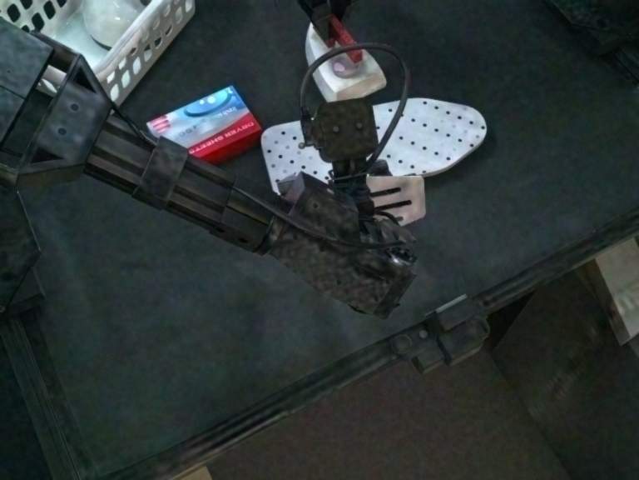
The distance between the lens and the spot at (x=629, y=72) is 98 cm.
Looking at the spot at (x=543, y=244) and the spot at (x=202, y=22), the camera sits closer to the spot at (x=543, y=244).
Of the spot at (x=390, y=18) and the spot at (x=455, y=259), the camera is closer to the spot at (x=455, y=259).
